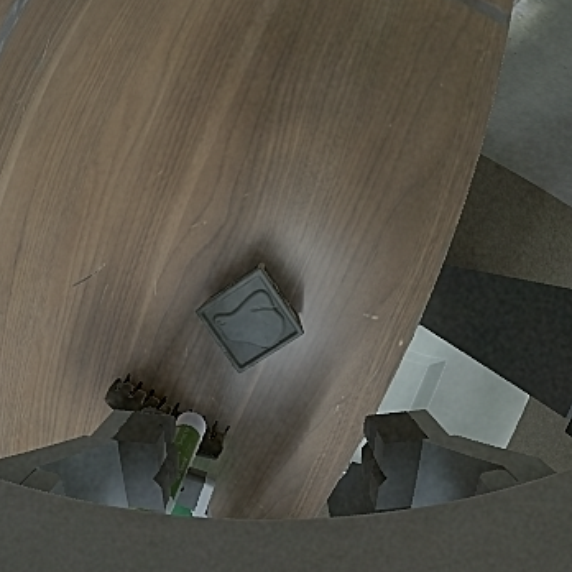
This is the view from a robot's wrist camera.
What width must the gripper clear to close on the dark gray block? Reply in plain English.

Probably around 5.8 centimeters.

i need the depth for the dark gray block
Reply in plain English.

That's 26.1 centimeters.

